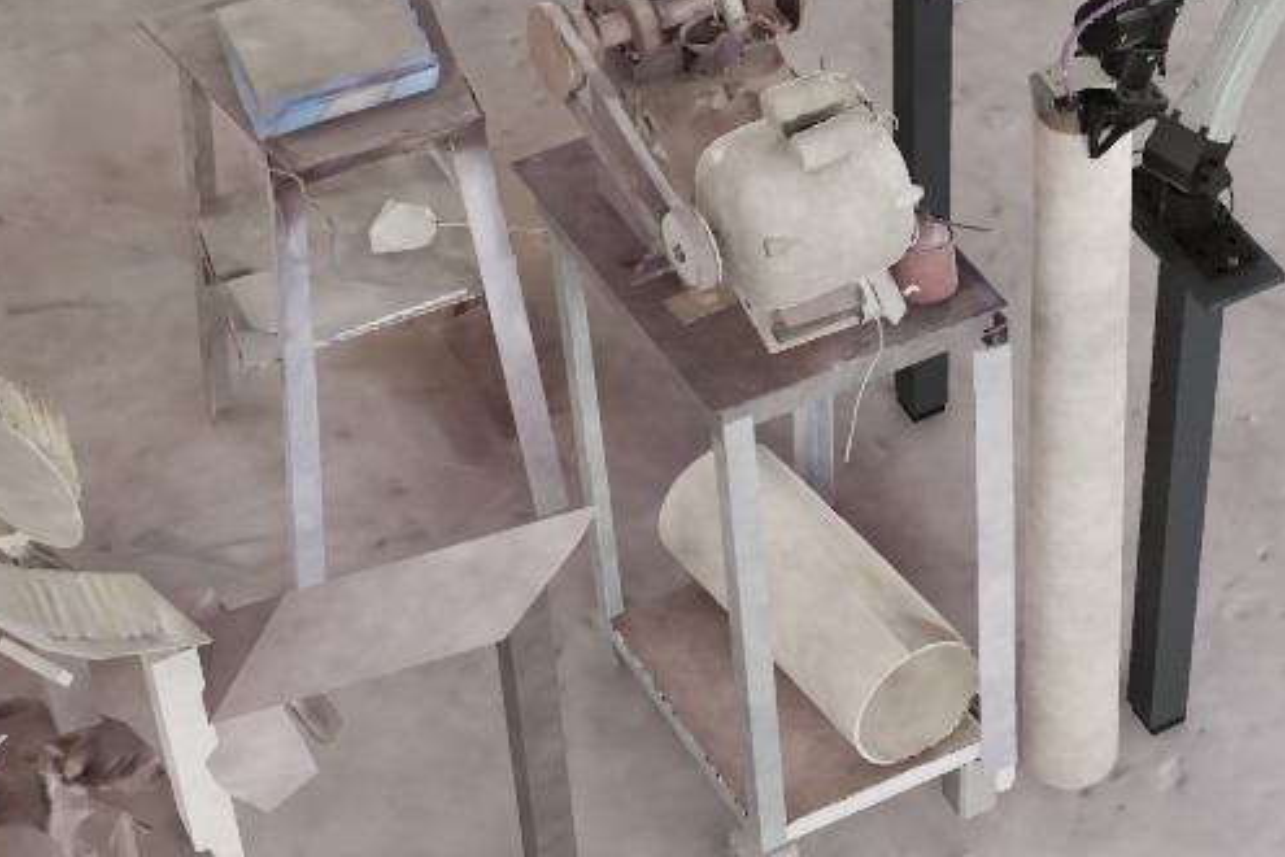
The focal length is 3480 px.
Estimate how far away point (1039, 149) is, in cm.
374.3
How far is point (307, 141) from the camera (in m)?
4.257
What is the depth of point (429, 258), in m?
4.566
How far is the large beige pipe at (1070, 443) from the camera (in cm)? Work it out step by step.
Real span ≈ 11.0 cm
Edge pixels: (1028, 443), (1123, 445)
Span in the image = √((1123 - 1028)² + (445 - 443)²) = 95 px
Depth = focal length · real span / span in the image = 3480 · 11.0 / 95 = 402.9 cm
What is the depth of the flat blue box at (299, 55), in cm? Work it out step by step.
Real span ≈ 24.2 cm
Edge pixels: (233, 76), (417, 20)
Span in the image = √((417 - 233)² + (76 - 20)²) = 192 px
Depth = focal length · real span / span in the image = 3480 · 24.2 / 192 = 438.6 cm
